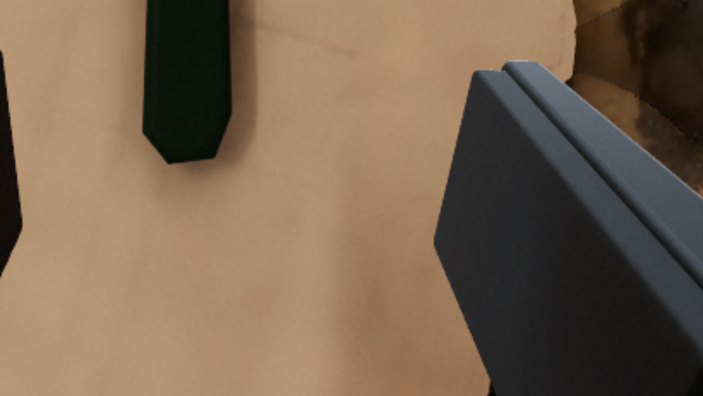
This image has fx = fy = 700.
- In three-dimensional space, how far apart are the surface at (484,264) and the surface at (554,213)? Answer in inches.
= 0.6
- What is the depth separation between the surface at (554,213) and the surface at (93,194), the farther of the two? Answer in inches.
= 5.0
- is the surface at (571,95) nearer to camera compared to the surface at (268,307)
Write 1 for yes and 0 for no.
= 1
